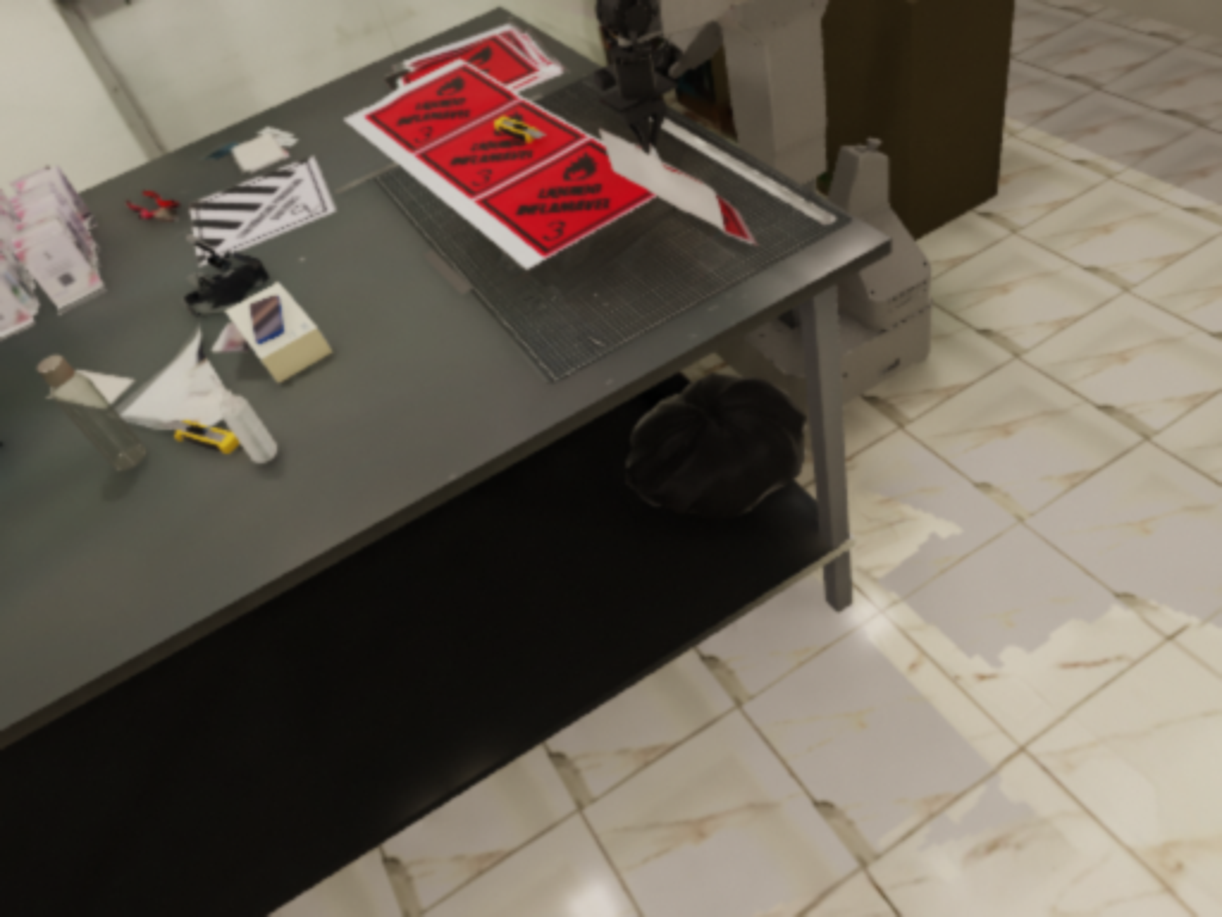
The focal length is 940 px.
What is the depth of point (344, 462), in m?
1.459
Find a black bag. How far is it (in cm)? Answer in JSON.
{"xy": [702, 454], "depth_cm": 213.4}
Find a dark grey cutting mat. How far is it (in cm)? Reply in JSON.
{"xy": [578, 299], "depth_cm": 161.2}
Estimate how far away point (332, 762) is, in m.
2.029
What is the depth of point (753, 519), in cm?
223.4
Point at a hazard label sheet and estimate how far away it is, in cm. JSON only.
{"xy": [683, 199], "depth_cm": 150.0}
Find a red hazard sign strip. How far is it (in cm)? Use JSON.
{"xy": [449, 120], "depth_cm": 219.1}
